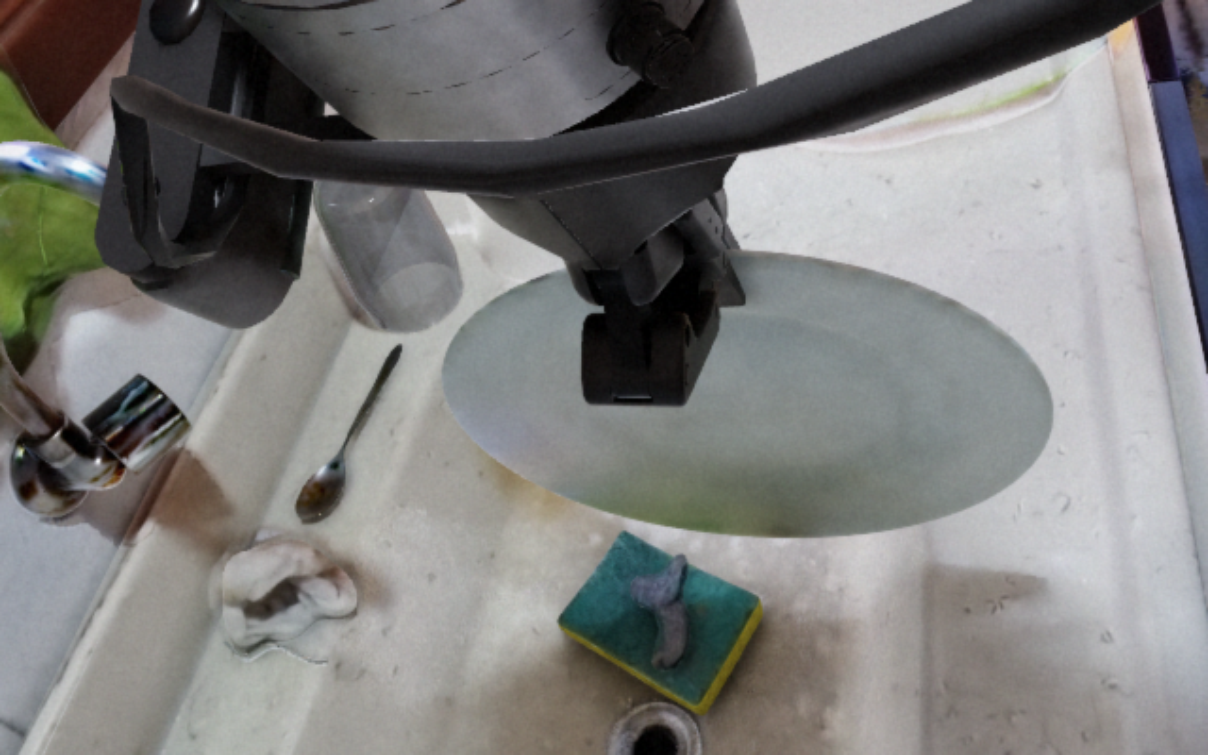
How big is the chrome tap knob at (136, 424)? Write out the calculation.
Actual span ~ 3.9 cm
Opposite edges: (109, 449), (169, 396)
Apparent span = sqrt((169 - 109)**2 + (449 - 396)**2) = 80 px
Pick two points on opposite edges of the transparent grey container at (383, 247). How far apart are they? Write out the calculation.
Actual span ~ 7.8 cm
Opposite edges: (340, 270), (439, 220)
Apparent span = sqrt((439 - 340)**2 + (270 - 220)**2) = 111 px
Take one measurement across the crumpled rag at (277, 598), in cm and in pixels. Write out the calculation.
Actual span ~ 7.7 cm
Opposite edges: (223, 593), (356, 606)
Apparent span = sqrt((356 - 223)**2 + (606 - 593)**2) = 134 px
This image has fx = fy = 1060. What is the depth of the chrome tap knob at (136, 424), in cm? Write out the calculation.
Depth = focal length * actual span / apparent span = 1060 * 3.9 / 80 = 51.7 cm
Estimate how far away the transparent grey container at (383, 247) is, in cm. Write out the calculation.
Depth = focal length * actual span / apparent span = 1060 * 7.8 / 111 = 74.5 cm
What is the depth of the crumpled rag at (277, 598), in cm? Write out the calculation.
Depth = focal length * actual span / apparent span = 1060 * 7.7 / 134 = 60.9 cm
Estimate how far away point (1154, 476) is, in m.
0.51
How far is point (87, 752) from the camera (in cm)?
55.7
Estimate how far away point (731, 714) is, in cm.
64.1
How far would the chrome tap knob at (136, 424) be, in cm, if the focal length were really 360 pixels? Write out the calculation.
Depth = focal length * actual span / apparent span = 360 * 3.9 / 80 = 17.6 cm
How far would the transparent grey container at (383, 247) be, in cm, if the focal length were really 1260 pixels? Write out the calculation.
Depth = focal length * actual span / apparent span = 1260 * 7.8 / 111 = 88.5 cm
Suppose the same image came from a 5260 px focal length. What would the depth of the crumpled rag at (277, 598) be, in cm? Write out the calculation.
Depth = focal length * actual span / apparent span = 5260 * 7.7 / 134 = 302.3 cm
